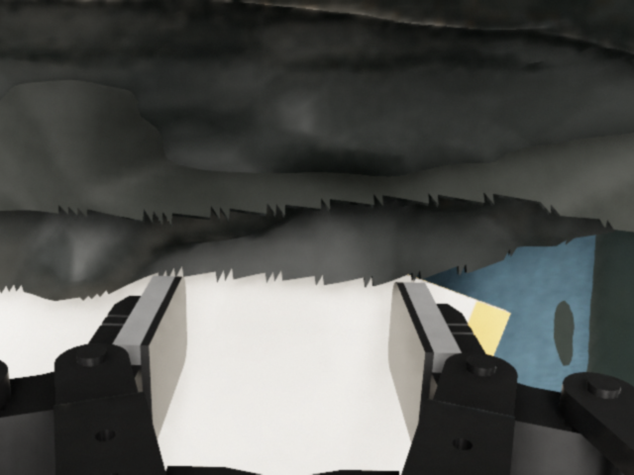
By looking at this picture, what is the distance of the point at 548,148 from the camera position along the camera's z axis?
15.6cm

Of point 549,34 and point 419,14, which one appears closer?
point 419,14

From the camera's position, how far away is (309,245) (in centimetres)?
16.4

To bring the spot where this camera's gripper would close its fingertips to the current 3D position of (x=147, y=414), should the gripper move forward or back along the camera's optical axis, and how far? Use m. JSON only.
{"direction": "back", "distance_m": 0.066}

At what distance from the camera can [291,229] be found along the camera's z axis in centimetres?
16.3

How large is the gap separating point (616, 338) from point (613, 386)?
0.383ft

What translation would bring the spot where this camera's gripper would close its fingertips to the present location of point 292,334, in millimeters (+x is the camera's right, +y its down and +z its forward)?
(0, 5, 18)

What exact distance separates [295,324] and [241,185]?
0.142 feet

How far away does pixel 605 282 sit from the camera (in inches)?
8.34

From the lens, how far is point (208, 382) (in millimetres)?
172

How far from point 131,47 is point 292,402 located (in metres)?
0.096

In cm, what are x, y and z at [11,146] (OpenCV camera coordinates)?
(-6.3, -1.9, 13.6)

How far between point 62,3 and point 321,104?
5.3cm

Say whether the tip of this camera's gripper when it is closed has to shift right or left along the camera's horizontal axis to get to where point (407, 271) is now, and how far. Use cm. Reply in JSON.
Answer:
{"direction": "right", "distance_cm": 2.9}

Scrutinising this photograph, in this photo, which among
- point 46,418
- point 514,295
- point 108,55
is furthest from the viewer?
point 514,295

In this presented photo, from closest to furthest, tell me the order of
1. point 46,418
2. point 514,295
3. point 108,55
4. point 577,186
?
point 46,418 → point 108,55 → point 577,186 → point 514,295

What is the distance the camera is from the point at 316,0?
110 millimetres

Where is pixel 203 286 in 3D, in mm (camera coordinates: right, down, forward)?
(-29, 12, 169)

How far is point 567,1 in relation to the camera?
4.62 inches

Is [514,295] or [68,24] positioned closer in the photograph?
[68,24]

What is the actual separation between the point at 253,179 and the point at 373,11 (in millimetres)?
48

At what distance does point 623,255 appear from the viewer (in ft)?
0.671

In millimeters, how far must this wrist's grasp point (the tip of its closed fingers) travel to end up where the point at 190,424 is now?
43

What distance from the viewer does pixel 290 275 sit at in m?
0.165

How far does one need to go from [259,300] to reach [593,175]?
0.084 m

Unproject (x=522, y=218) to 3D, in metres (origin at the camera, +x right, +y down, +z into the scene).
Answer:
(0.051, -0.005, 0.167)
